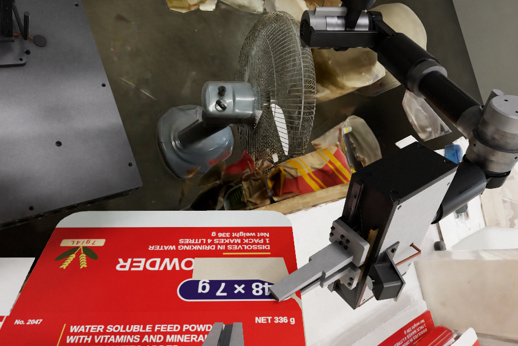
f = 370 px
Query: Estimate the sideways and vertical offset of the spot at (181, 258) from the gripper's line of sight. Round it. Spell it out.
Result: left two inches / up one inch
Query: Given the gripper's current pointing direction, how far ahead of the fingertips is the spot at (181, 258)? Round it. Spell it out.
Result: six inches
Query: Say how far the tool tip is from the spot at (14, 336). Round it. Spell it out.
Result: eight inches
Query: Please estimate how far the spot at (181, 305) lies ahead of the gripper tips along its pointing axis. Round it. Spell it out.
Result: five inches
